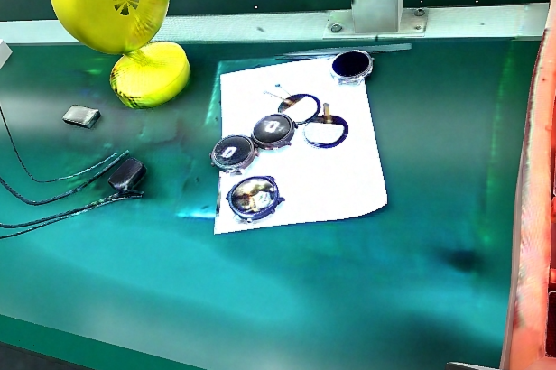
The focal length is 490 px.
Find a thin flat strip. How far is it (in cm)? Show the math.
Position in the image: (322, 53)
Edge pixels: (288, 56), (411, 46)
Apparent span = √((411 − 288)² + (56 − 46)²) = 123 px
Real span ≈ 13.0 cm
Depth = focal length × real span / apparent span = 490 × 13.0 / 123 = 51.8 cm
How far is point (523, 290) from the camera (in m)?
0.309
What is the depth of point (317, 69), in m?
0.524
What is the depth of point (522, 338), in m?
0.292
